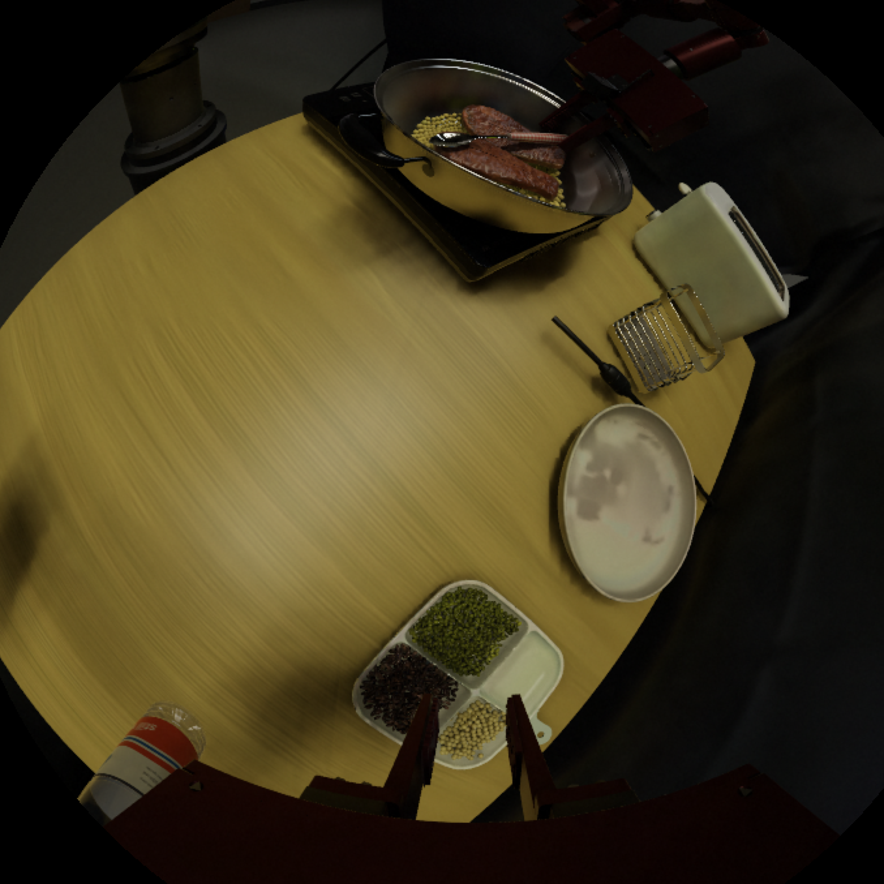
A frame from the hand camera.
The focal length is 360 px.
How far forward along the tool axis does the white plate at x=627, y=473 sit relative to the gripper's fingertips, in millimetres?

226mm.

how far in front of the tool tip is the spot at pixel x=320, y=726, along the approach
[millimetres]

106mm.

What lateral correction lines the TCP up with the silver wire basket at x=644, y=383, in millimetres?

210mm to the right.

